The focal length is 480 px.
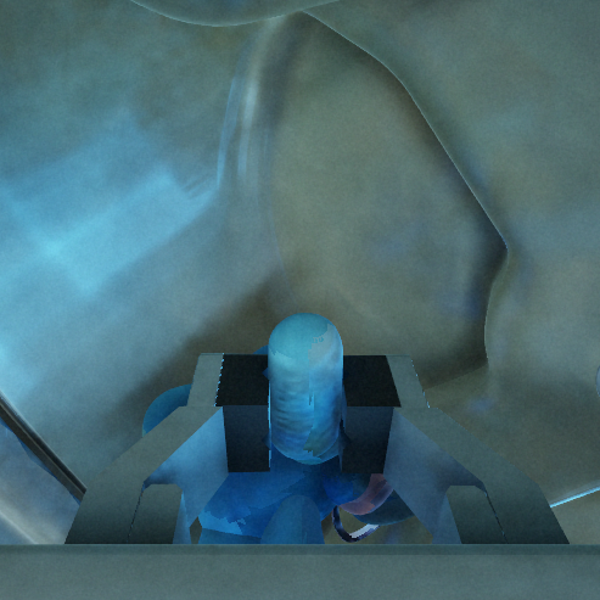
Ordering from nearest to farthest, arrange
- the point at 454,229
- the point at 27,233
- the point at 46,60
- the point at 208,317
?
the point at 46,60, the point at 27,233, the point at 454,229, the point at 208,317

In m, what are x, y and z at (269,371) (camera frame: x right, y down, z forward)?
(-0.006, 0.014, 0.093)

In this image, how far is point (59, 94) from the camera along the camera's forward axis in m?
0.070

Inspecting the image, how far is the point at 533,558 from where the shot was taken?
0.054m

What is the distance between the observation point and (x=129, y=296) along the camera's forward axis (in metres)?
0.118

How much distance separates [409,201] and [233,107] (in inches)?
1.91

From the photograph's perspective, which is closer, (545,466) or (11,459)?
(11,459)

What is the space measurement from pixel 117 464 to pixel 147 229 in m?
0.060

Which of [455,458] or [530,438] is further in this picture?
[530,438]

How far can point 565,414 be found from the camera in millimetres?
115

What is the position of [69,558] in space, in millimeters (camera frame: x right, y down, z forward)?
(-25, 28, 52)

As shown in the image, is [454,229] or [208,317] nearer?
[454,229]

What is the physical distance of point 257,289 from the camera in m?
0.160

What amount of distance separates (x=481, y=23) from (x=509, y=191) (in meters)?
0.029

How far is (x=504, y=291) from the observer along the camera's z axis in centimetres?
10.5

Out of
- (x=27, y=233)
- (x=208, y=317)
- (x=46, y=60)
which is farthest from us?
(x=208, y=317)

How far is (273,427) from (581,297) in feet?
0.214

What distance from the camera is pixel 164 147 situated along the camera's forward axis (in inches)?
4.03

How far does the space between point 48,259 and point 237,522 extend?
0.232 feet

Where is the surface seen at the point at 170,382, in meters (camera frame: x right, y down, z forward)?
(-0.038, 0.024, 0.139)

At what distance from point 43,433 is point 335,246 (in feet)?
0.296

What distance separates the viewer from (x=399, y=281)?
13.7 centimetres

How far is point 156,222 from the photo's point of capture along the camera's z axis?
11.4 cm
